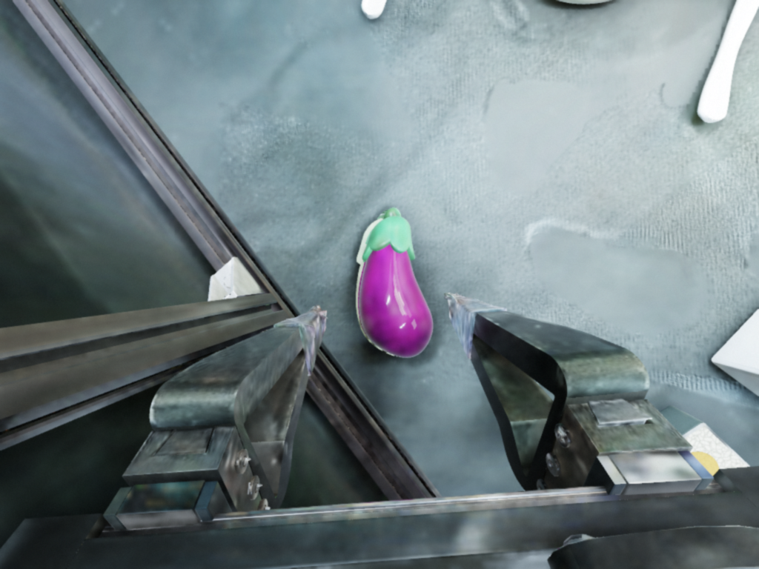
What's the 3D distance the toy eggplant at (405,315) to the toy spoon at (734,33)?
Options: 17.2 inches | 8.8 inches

8.8 inches

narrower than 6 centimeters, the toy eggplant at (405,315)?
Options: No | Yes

Yes

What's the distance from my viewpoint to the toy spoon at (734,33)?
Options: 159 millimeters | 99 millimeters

159 millimeters

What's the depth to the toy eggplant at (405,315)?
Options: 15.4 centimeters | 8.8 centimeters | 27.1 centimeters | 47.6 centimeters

15.4 centimeters

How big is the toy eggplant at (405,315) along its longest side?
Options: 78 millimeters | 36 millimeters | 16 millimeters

78 millimeters

